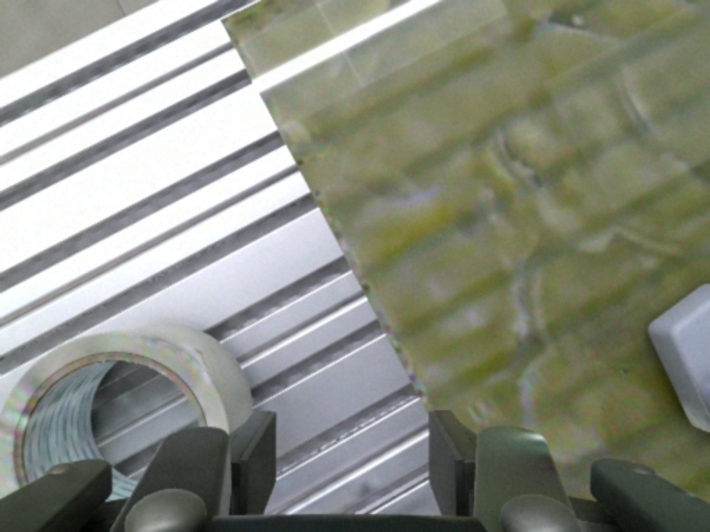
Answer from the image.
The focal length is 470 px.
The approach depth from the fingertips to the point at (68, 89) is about 133 mm.
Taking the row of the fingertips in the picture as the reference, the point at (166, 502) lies below it.
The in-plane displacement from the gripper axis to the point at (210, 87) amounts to 82 mm to the left and 156 mm up.
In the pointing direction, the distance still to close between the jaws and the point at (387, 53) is 128 mm.
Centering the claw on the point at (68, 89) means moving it 167 mm to the left and 159 mm up.
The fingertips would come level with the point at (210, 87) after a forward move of 125 mm.
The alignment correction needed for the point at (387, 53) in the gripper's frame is 19 mm to the right and 178 mm up.
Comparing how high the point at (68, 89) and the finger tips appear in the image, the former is higher.
